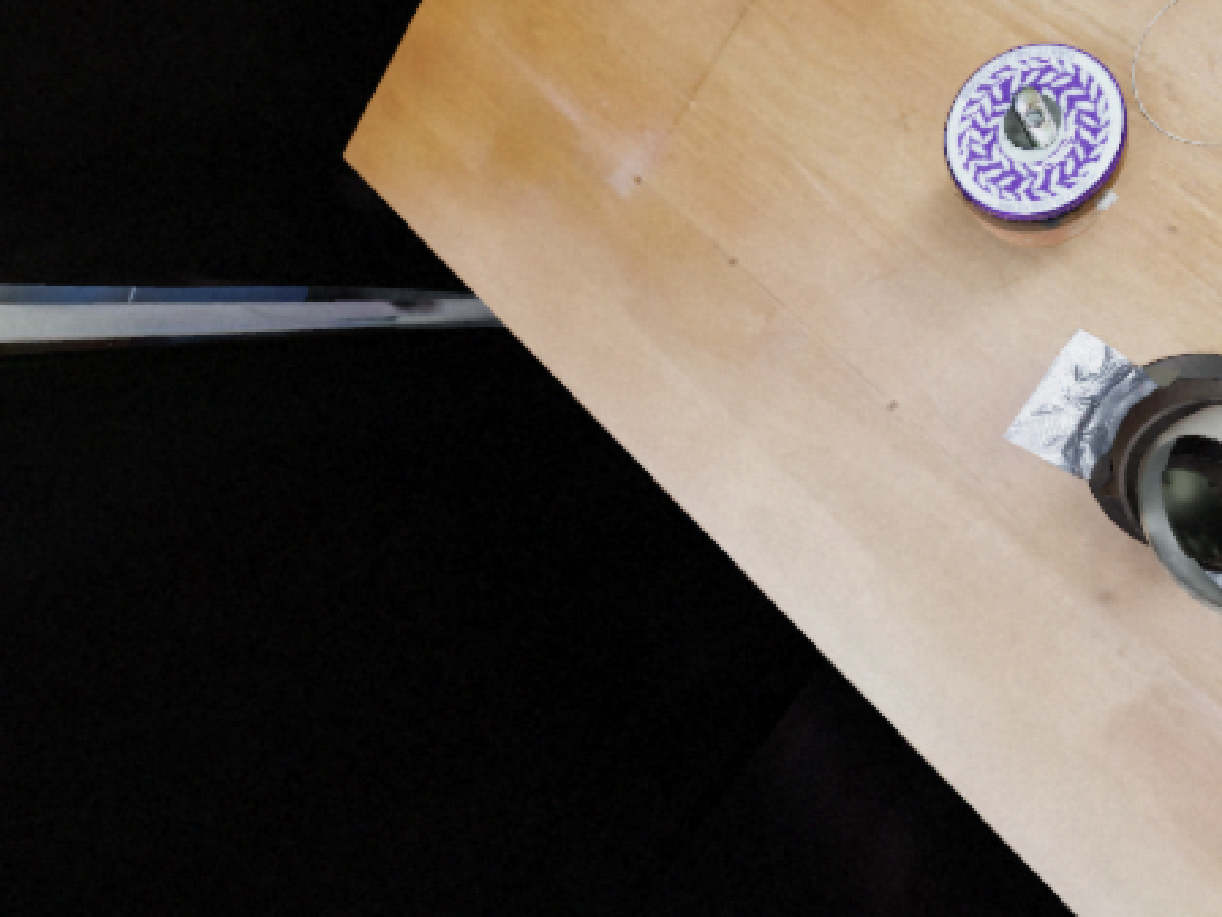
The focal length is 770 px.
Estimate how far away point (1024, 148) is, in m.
0.29
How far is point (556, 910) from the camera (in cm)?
57.0
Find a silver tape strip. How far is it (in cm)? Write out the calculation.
Position in the image: (1092, 382)
Endpoints: (1050, 464), (1123, 356)
Size in pixels = sqrt((1123 - 1050)**2 + (464 - 356)**2) = 130 px
Physical size ~ 6.8 cm
Distance = focal length * physical size / size in pixels = 770 * 6.8 / 130 = 40.3 cm
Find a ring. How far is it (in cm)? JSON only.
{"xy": [1190, 510], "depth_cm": 33.3}
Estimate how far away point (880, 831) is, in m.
0.75
